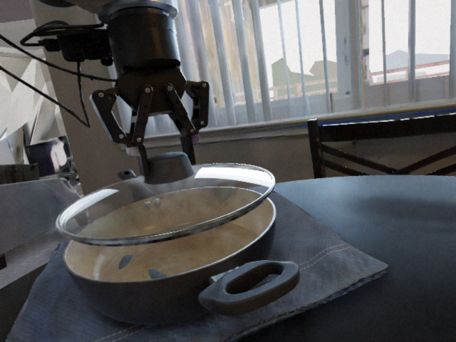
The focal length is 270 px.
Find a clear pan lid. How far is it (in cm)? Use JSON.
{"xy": [183, 206], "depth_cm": 26.7}
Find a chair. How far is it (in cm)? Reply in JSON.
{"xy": [357, 130], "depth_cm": 78.2}
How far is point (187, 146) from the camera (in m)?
0.350
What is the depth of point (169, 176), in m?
0.324
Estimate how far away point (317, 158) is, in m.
0.788
